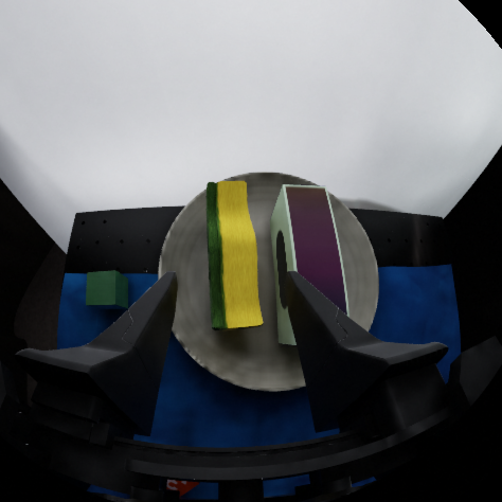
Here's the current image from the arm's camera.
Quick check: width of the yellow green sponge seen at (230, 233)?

30 mm

